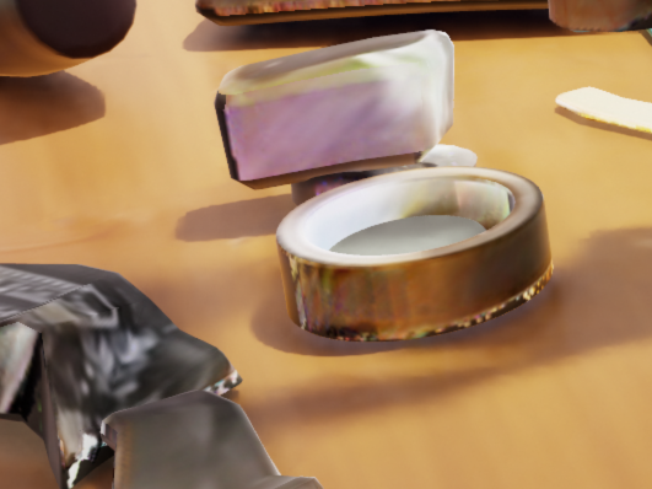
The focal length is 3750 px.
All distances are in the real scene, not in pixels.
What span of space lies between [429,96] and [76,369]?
0.101 m

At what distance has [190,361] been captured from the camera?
61.8 cm

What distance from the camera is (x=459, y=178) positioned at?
657mm

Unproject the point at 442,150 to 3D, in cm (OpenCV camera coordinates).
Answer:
(2.2, -1.8, 70.2)

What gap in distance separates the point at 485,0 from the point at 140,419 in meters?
0.200

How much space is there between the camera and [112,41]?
758 mm

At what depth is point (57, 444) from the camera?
23.43 inches

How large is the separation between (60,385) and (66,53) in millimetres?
165

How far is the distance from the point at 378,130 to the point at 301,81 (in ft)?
0.054

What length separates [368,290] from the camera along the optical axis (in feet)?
2.050

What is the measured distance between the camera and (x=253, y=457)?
58.3cm

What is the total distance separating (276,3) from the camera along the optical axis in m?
0.784

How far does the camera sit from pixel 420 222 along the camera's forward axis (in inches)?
25.62

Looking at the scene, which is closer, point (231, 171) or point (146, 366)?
point (146, 366)

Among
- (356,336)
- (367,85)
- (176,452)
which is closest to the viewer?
(176,452)

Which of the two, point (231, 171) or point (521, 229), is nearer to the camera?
point (521, 229)

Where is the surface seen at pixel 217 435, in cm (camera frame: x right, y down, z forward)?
(-1.7, 3.0, 58.7)
